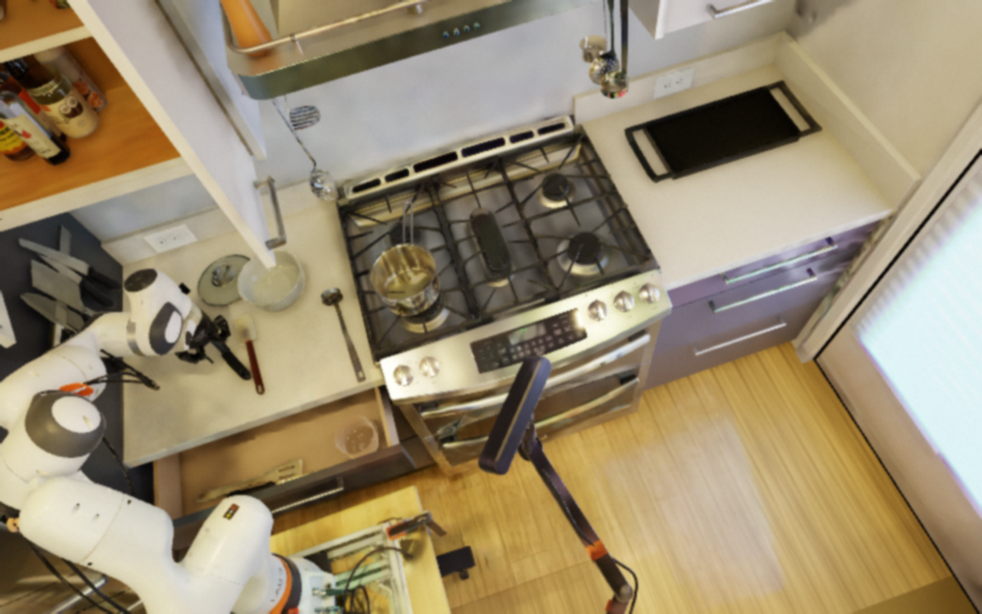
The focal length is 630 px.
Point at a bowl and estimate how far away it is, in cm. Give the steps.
Pixel: (252, 283)
Endpoints: (239, 293), (302, 272)
Size in the image = sqrt((302 - 239)^2 + (293 - 272)^2) = 66 px
Actual size ≈ 18.5 cm
Distance from the camera = focal length * actual size / size in the image = 630 * 18.5 / 66 = 176.6 cm
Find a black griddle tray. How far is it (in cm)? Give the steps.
Pixel: (753, 110)
Endpoints: (636, 158), (804, 106)
Size in the image = sqrt((804 - 636)^2 + (158 - 106)^2) = 176 px
Actual size ≈ 52.7 cm
Distance from the camera = focal length * actual size / size in the image = 630 * 52.7 / 176 = 188.6 cm
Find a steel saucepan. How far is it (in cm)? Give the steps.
Pixel: (425, 269)
Endpoints: (368, 276), (429, 250)
Size in the image = sqrt((429 - 368)^2 + (276 - 250)^2) = 66 px
Actual size ≈ 16.8 cm
Distance from the camera = focal length * actual size / size in the image = 630 * 16.8 / 66 = 160.4 cm
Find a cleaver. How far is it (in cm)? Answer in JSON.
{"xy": [70, 296], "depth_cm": 154.8}
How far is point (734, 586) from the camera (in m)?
2.089
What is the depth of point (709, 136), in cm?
184.9
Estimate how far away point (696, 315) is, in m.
1.937
